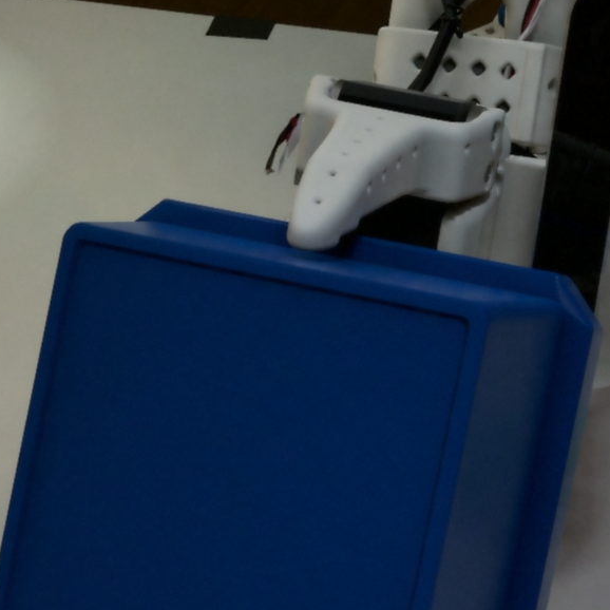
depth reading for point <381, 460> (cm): 42.2
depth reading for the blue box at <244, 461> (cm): 43.3
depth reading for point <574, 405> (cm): 45.3
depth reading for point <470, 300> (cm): 41.8
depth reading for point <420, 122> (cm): 49.7
